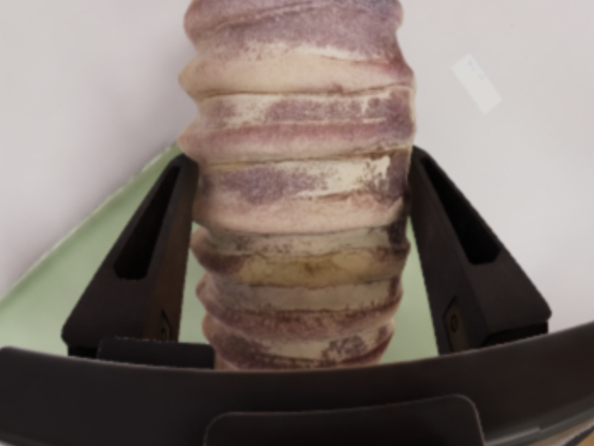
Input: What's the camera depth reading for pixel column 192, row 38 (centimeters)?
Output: 10.4
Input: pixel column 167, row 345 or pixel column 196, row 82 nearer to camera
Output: pixel column 167, row 345
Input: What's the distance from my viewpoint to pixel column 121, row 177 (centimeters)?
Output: 23.1
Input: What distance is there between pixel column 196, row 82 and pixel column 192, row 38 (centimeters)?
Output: 1.6
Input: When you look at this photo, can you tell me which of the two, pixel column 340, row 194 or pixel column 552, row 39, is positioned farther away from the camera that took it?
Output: pixel column 552, row 39
